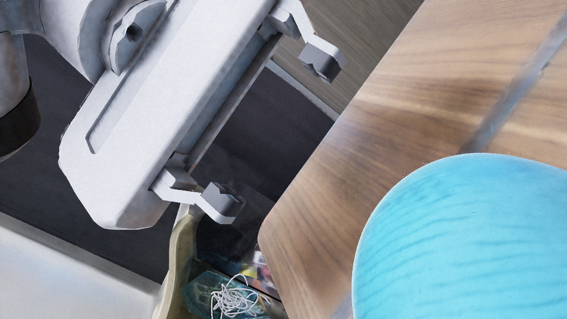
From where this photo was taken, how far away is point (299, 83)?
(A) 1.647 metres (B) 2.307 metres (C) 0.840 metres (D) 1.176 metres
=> (A) 1.647 metres
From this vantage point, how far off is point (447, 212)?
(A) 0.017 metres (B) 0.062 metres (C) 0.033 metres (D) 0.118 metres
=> (D) 0.118 metres
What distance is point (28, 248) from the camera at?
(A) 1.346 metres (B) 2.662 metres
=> (A) 1.346 metres
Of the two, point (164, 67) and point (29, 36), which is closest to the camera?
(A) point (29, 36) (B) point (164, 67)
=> (B) point (164, 67)
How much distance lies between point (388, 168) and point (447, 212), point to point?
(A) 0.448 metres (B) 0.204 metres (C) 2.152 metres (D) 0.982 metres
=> (B) 0.204 metres
